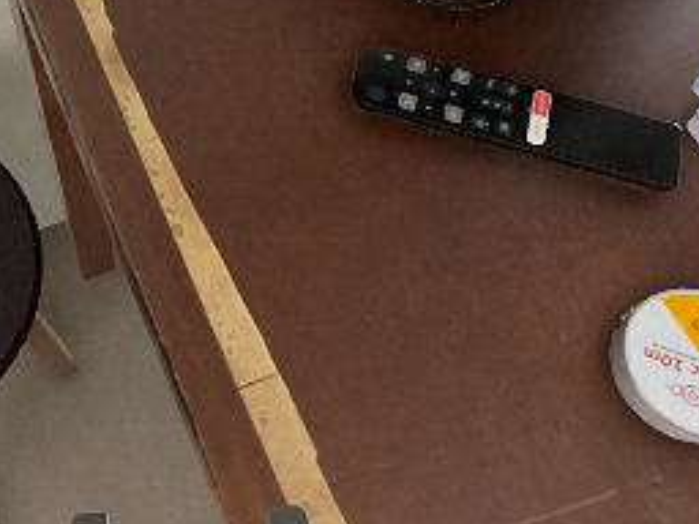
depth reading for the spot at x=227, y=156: 40.4 centimeters
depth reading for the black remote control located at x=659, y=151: 44.0 centimeters
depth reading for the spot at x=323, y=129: 42.2 centimeters
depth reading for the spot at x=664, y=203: 44.7 centimeters
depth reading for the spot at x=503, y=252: 41.8 centimeters
